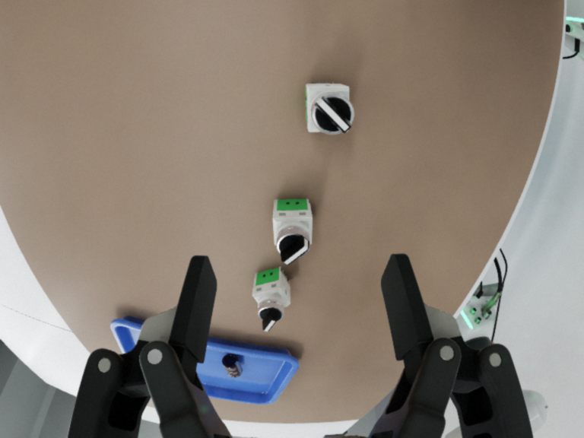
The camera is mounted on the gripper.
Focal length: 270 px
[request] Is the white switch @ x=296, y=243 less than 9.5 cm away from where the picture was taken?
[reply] No
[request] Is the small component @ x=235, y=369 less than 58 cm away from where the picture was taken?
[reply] Yes
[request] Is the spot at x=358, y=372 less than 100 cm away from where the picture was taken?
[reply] Yes
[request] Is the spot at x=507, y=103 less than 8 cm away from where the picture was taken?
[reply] No
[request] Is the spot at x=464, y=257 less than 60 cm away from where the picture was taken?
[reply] Yes
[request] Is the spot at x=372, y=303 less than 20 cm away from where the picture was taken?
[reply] No
